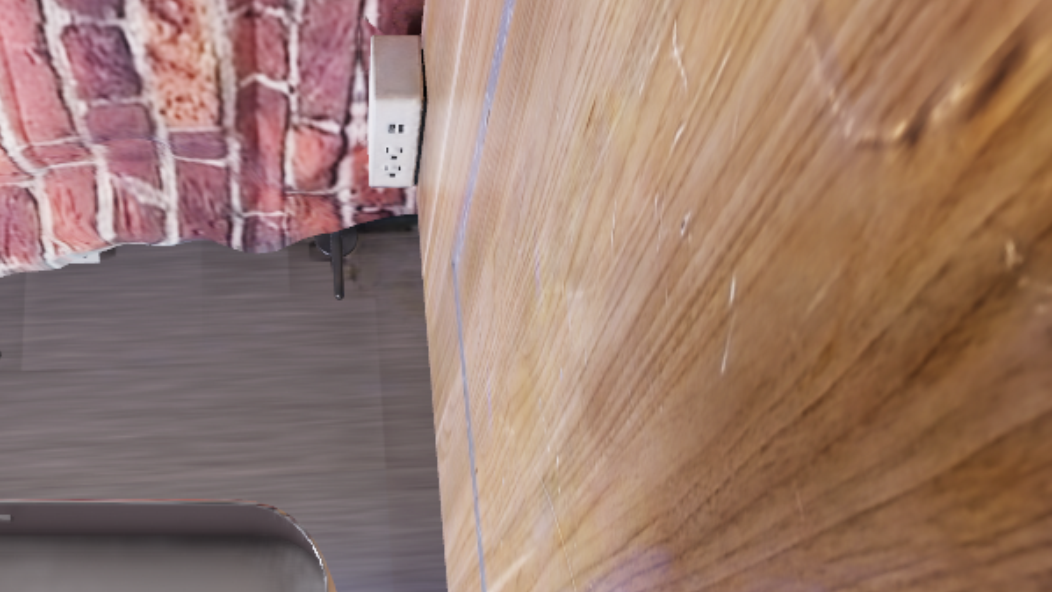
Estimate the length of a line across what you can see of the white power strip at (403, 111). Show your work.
Real size: about 5.1 cm
Edges: (368, 110), (426, 112)
Size in the image = sqrt((426 - 368)^2 + (112 - 110)^2) = 58 px
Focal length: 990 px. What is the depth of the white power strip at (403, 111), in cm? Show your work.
Depth = focal length * real size / size in the image = 990 * 5.1 / 58 = 87.1 cm
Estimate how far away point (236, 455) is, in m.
2.08
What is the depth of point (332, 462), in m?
2.09
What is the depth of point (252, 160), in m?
1.06
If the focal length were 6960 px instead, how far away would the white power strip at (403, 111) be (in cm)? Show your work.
Depth = focal length * real size / size in the image = 6960 * 5.1 / 58 = 612.0 cm
